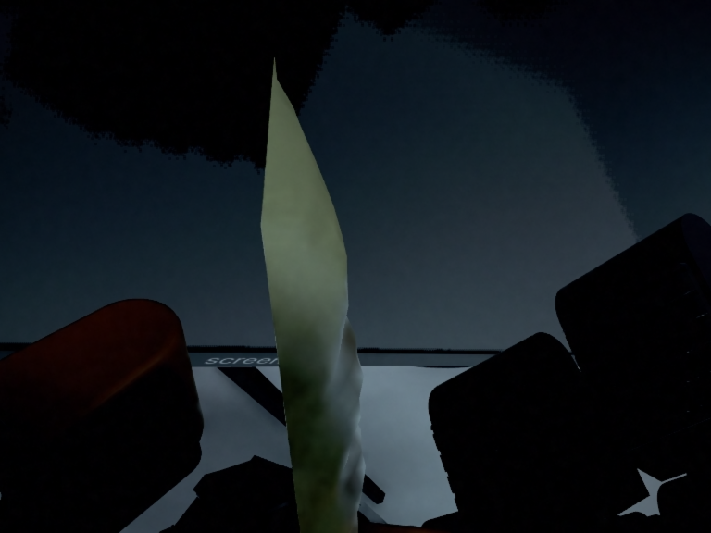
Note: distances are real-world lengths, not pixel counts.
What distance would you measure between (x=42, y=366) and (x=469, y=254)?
259mm

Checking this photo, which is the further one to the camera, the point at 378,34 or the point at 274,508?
the point at 274,508

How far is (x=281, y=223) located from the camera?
0.360ft

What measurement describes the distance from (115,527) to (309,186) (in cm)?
5.7

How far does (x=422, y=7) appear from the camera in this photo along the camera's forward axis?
0.20m

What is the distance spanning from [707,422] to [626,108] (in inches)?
7.47

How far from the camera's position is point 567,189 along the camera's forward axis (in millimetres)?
321

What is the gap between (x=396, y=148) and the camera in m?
0.26

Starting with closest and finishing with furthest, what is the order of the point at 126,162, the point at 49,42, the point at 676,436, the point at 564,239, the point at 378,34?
the point at 676,436 < the point at 49,42 < the point at 378,34 < the point at 126,162 < the point at 564,239

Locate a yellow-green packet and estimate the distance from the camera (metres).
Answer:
[296,294], 0.119 metres

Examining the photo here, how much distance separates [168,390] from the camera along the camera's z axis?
113 mm

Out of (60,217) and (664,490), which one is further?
(60,217)

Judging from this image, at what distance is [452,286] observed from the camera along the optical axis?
38.4 centimetres

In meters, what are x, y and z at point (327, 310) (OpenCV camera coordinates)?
(-0.004, 0.007, 0.129)

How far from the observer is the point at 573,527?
0.410 feet

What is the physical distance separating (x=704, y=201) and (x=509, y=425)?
0.29 meters

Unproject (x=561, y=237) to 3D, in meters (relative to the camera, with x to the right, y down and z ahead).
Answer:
(0.092, -0.013, 0.365)

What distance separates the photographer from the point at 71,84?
0.637ft
